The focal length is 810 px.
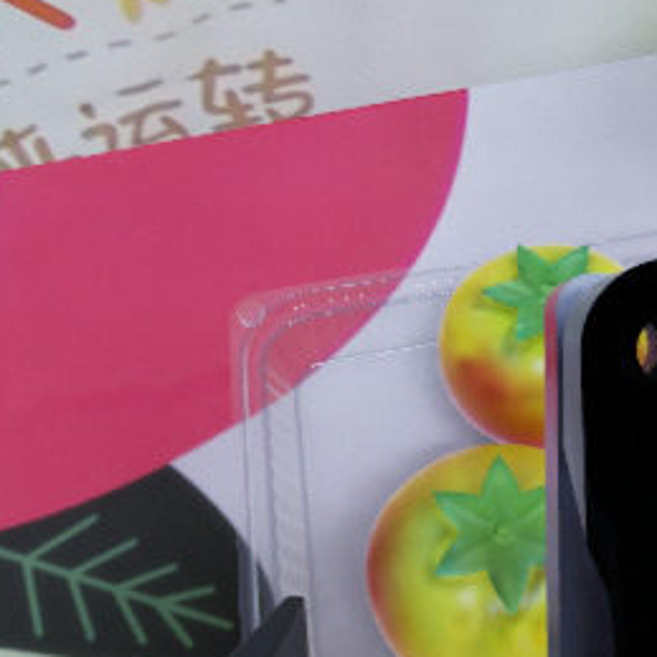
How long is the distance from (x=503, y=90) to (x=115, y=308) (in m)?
0.19

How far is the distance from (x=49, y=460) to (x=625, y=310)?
0.32 meters

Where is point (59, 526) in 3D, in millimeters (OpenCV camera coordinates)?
(-89, 67, 305)

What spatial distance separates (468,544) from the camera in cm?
21.0

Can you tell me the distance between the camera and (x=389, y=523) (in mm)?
226

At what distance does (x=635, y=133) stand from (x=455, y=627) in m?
0.23

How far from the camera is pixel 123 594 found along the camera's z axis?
0.959ft

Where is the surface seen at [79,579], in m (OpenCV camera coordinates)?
(-0.080, 0.083, 0.296)

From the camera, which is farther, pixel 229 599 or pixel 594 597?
pixel 229 599

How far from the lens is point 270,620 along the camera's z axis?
0.434 feet

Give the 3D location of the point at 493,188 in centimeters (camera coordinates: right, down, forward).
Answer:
(7.2, -6.0, 33.6)

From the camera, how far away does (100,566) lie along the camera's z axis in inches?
11.70

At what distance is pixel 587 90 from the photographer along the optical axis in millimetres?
350

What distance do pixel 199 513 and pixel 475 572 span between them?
123 mm

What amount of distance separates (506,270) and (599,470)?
241 millimetres

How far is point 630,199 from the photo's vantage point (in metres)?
0.33

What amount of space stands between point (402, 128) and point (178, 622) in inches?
8.39

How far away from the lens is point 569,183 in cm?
33.2

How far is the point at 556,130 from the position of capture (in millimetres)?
343
